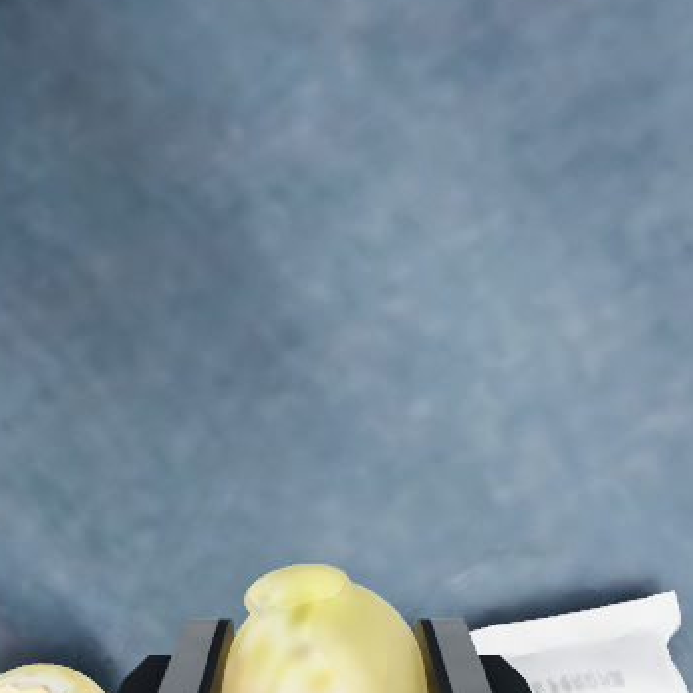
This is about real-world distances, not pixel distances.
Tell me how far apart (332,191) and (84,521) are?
108mm

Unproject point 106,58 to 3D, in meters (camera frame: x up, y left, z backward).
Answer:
(0.067, 0.056, -0.134)

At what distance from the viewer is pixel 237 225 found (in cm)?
14.2

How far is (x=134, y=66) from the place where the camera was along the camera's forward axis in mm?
134

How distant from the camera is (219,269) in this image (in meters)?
0.14

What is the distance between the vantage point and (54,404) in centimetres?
14.7

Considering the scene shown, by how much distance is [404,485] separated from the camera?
0.15 metres

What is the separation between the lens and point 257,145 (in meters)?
0.14

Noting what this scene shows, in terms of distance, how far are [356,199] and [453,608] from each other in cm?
11.3

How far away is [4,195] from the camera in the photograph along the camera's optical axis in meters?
0.14

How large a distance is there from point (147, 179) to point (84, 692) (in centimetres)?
12.8

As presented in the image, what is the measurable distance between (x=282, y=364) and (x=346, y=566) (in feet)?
0.19

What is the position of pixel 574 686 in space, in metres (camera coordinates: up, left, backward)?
(-0.084, -0.056, -0.146)

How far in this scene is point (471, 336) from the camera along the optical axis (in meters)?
0.15
